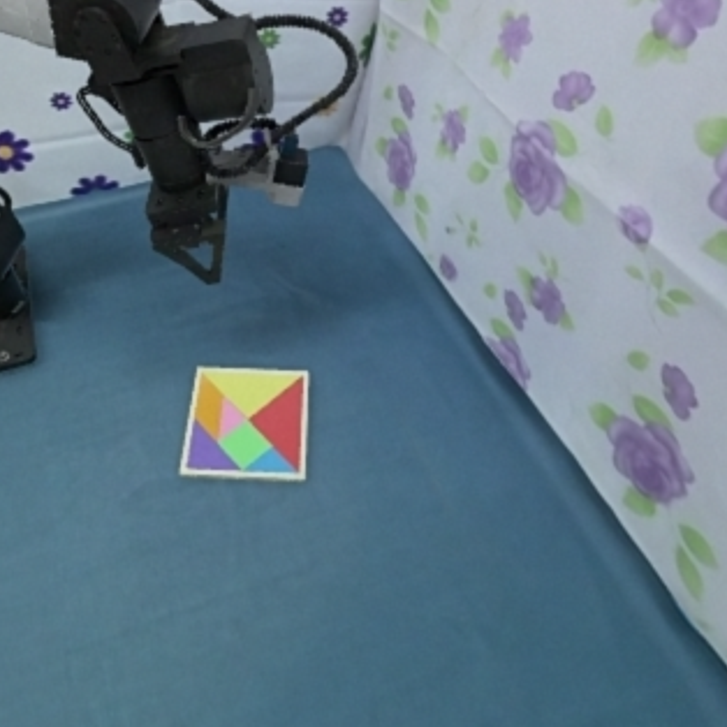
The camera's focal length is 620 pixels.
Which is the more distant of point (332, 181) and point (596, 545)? That's point (332, 181).
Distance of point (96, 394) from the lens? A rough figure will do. The depth is 27 in.
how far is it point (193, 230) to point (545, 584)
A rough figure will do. I'd say 19 in.
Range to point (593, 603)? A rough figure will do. I'd say 25 in.
